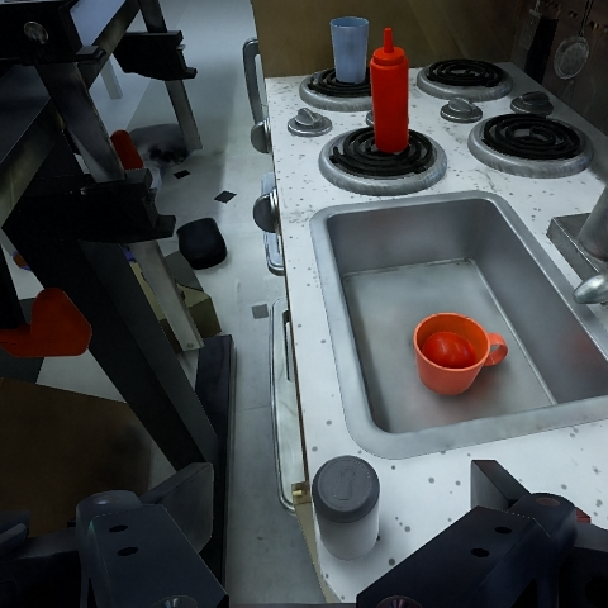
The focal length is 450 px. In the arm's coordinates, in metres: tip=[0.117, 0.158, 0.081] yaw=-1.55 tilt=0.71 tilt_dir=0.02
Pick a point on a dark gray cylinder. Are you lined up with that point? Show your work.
Dark gray cylinder: pixel (345, 478)
Spot straight below the gripper: (351, 568)
Offset right in the image ~ -0.002 m
Offset up in the image ~ 0.019 m
Image right, in the arm's axes = (cos(yaw), sin(yaw)) = (cos(-1.55), sin(-1.55)) = (0.021, -1.000)
Image up, in the arm's axes = (-sin(yaw), cos(yaw)) = (1.000, 0.021)
Move = offset right * image right + offset up * image up = -0.002 * (0.021, -1.000) + 0.019 * (1.000, 0.021) = (0.019, 0.002) m
Target = tip + move = (0.117, 0.158) + (0.019, 0.002) = (0.136, 0.160) m
Length of the move = sqrt(0.019**2 + 0.002**2) = 0.019 m
Lined up (within 0.02 m)? 0.019 < 0.02, so yes
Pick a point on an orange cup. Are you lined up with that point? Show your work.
Orange cup: pixel (454, 322)
Spot straight below the gripper: (351, 568)
Offset right in the image ~ 0.075 m
Offset up in the image ~ 0.185 m
Image right, in the arm's axes = (cos(yaw), sin(yaw)) = (cos(-1.55), sin(-1.55)) = (0.021, -1.000)
Image up, in the arm's axes = (-sin(yaw), cos(yaw)) = (1.000, 0.021)
Move = offset right * image right + offset up * image up = 0.075 * (0.021, -1.000) + 0.185 * (1.000, 0.021) = (0.187, -0.071) m
Target = tip + move = (0.117, 0.158) + (0.187, -0.071) = (0.304, 0.087) m
Length of the move = sqrt(0.187**2 + (-0.071)**2) = 0.200 m
Lined up (within 0.02 m)? 0.200 >= 0.02, so no
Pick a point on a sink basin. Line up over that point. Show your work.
Sink basin: pixel (542, 331)
Spot straight below the gripper: (351, 568)
Offset right in the image ~ 0.144 m
Offset up in the image ~ 0.177 m
Image right, in the arm's axes = (cos(yaw), sin(yaw)) = (cos(-1.55), sin(-1.55)) = (0.021, -1.000)
Image up, in the arm's axes = (-sin(yaw), cos(yaw)) = (1.000, 0.021)
Move = offset right * image right + offset up * image up = 0.144 * (0.021, -1.000) + 0.177 * (1.000, 0.021) = (0.180, -0.140) m
Target = tip + move = (0.117, 0.158) + (0.180, -0.140) = (0.297, 0.018) m
Length of the move = sqrt(0.180**2 + (-0.140)**2) = 0.228 m
Lined up to begin with (within 0.02 m)? 0.228 >= 0.02, so no
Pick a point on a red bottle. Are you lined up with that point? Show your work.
Red bottle: pixel (386, 85)
Spot straight below the gripper: (351, 568)
Offset right in the image ~ 0.022 m
Offset up in the image ~ 0.361 m
Image right, in the arm's axes = (cos(yaw), sin(yaw)) = (cos(-1.55), sin(-1.55)) = (0.021, -1.000)
Image up, in the arm's axes = (-sin(yaw), cos(yaw)) = (1.000, 0.021)
Move = offset right * image right + offset up * image up = 0.022 * (0.021, -1.000) + 0.361 * (1.000, 0.021) = (0.361, -0.014) m
Target = tip + move = (0.117, 0.158) + (0.361, -0.014) = (0.478, 0.144) m
Length of the move = sqrt(0.361**2 + (-0.014)**2) = 0.361 m
Lined up (within 0.02 m)? 0.361 >= 0.02, so no
